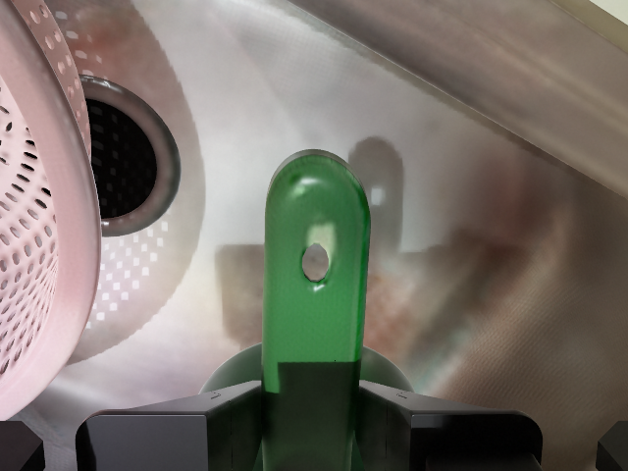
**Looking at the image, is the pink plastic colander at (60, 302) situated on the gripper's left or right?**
Left.

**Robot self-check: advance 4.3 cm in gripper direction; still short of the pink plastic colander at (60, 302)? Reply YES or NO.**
NO.

